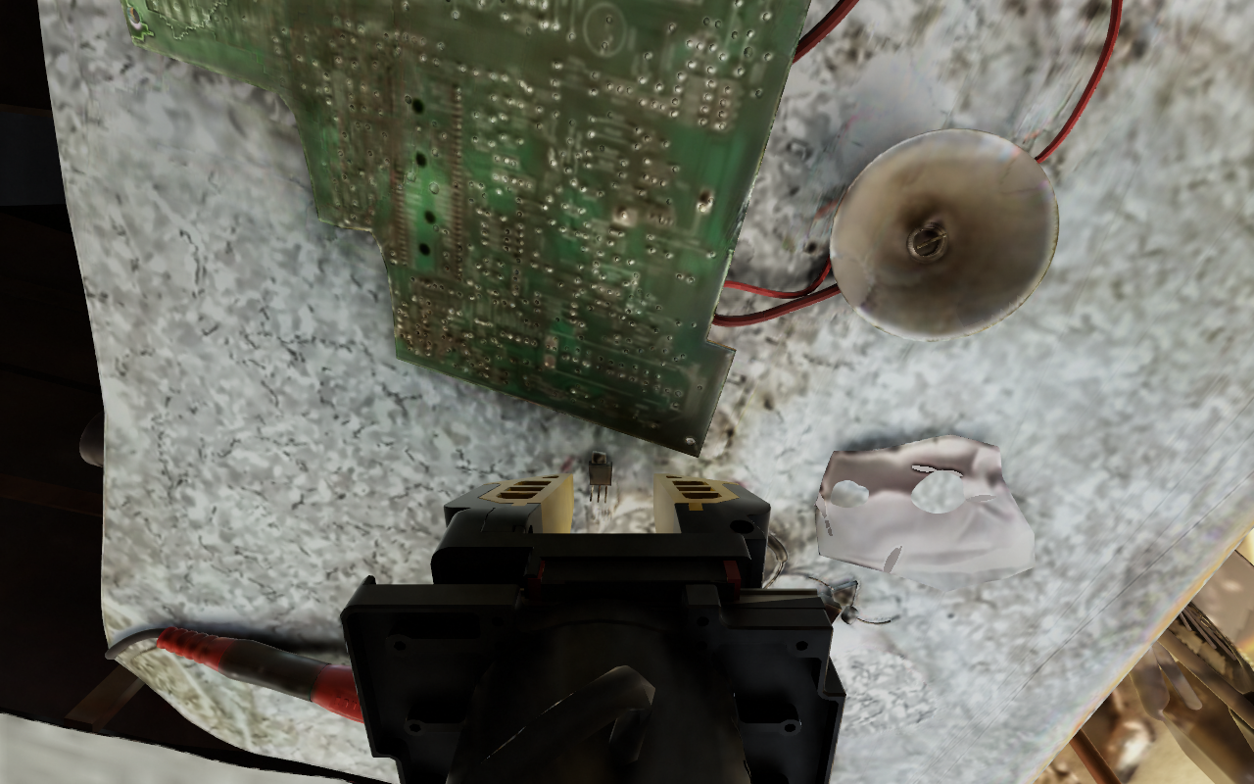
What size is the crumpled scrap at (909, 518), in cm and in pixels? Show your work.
Actual size ≈ 8.0 cm
Edge pixels: (816, 532), (1015, 503)
Apparent size = √((1015 − 816)² + (532 − 503)²) = 201 px
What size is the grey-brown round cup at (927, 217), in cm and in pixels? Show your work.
Actual size ≈ 5.9 cm
Edge pixels: (871, 161), (1018, 308)
Apparent size = √((1018 − 871)² + (308 − 161)²) = 208 px
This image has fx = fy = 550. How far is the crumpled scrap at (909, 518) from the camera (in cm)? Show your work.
Depth = focal length × actual size / apparent size = 550 × 8.0 / 201 = 21.9 cm
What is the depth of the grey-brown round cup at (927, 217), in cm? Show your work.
Depth = focal length × actual size / apparent size = 550 × 5.9 / 208 = 15.6 cm
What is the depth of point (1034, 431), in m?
0.211
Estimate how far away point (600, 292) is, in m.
0.160
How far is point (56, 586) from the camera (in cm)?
37.7
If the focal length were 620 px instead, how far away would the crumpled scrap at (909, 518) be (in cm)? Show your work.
Depth = focal length × actual size / apparent size = 620 × 8.0 / 201 = 24.7 cm
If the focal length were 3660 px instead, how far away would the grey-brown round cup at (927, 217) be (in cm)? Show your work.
Depth = focal length × actual size / apparent size = 3660 × 5.9 / 208 = 103.8 cm
